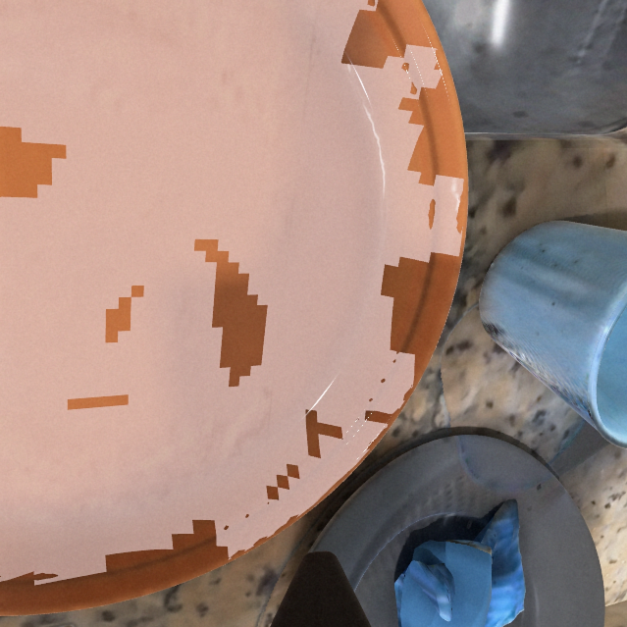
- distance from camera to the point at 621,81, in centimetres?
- 35.8 centimetres.
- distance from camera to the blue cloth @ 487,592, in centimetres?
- 29.7 centimetres.
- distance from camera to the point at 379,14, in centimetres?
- 20.5 centimetres.
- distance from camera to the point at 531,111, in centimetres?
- 39.9 centimetres.
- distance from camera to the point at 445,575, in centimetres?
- 30.1 centimetres.
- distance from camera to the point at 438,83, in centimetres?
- 21.7 centimetres.
